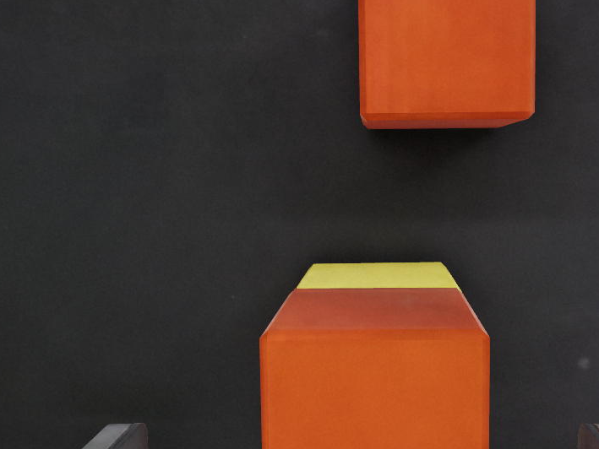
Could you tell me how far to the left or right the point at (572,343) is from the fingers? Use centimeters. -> That's 7.5cm to the right.
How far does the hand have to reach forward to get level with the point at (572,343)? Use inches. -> That'd be 3.9in.
